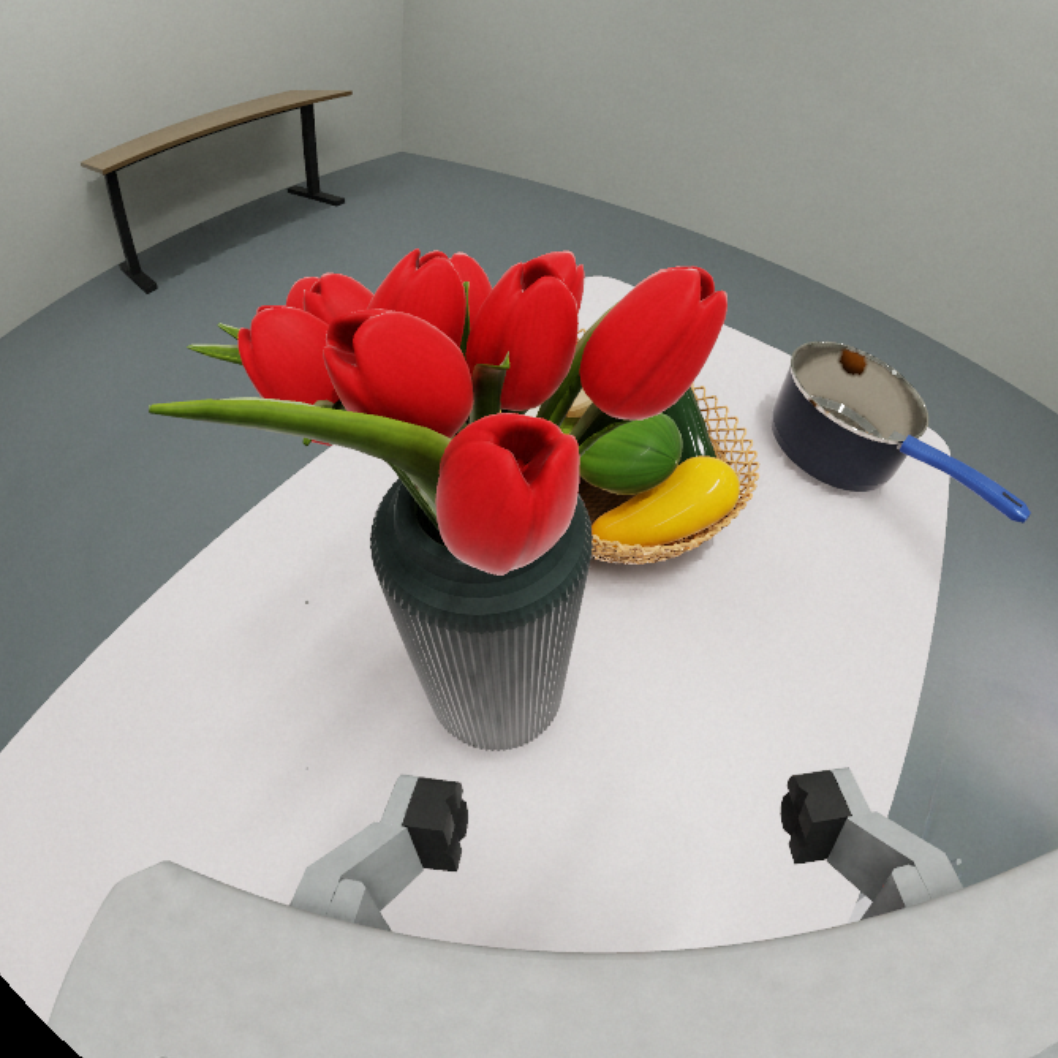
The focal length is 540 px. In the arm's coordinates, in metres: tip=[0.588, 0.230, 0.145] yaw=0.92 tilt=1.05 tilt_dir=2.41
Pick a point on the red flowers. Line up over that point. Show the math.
Red flowers: pixel (443, 380)
Spot straight below the gripper: (561, 851)
Offset right in the image ≈ -0.051 m
Offset up in the image ≈ 0.082 m
Image right, in the arm's axes = (cos(yaw), sin(yaw)) = (cos(0.92), sin(0.92)) = (0.606, 0.796)
Image up, in the arm's axes = (-sin(yaw), cos(yaw)) = (-0.796, 0.606)
Move = offset right × image right + offset up × image up = -0.051 × (0.606, 0.796) + 0.082 × (-0.796, 0.606) = (-0.096, 0.009) m
Target = tip + move = (0.588, 0.230) + (-0.096, 0.009) = (0.492, 0.239) m
Distance to move = √((-0.096)² + 0.009²) = 0.096 m
Lined up to begin with (within 0.02 m)? 0.096 ≥ 0.02, so no
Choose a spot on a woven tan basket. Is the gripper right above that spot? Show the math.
Woven tan basket: pixel (606, 549)
Spot straight below the gripper: (561, 851)
Offset right in the image ≈ 0.023 m
Offset up in the image ≈ 0.210 m
Image right, in the arm's axes = (cos(yaw), sin(yaw)) = (cos(0.92), sin(0.92)) = (0.606, 0.796)
Image up, in the arm's axes = (-sin(yaw), cos(yaw)) = (-0.796, 0.606)
Move = offset right × image right + offset up × image up = 0.023 × (0.606, 0.796) + 0.210 × (-0.796, 0.606) = (-0.153, 0.146) m
Target = tip + move = (0.588, 0.230) + (-0.153, 0.146) = (0.435, 0.376) m
Distance to move = √((-0.153)² + 0.146²) = 0.211 m
Lined up (within 0.02 m)? 0.211 ≥ 0.02, so no
